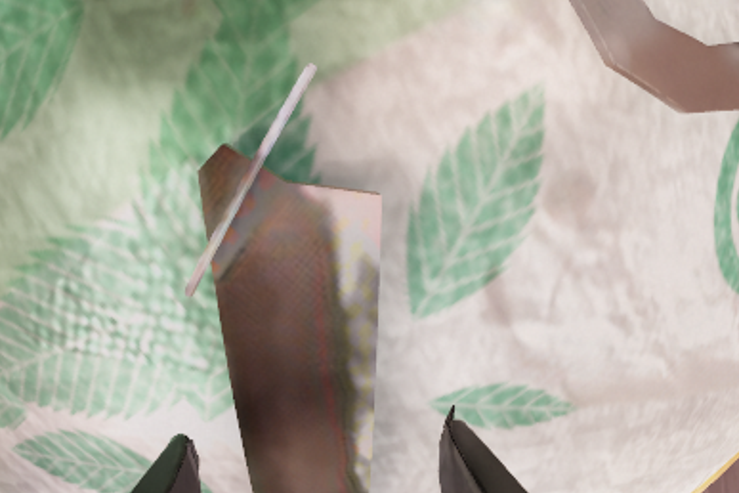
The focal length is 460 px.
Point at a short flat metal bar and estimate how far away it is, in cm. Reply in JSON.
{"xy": [289, 295], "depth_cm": 9.7}
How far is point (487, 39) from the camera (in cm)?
9.1
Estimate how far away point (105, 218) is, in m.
0.098
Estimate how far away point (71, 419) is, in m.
0.111
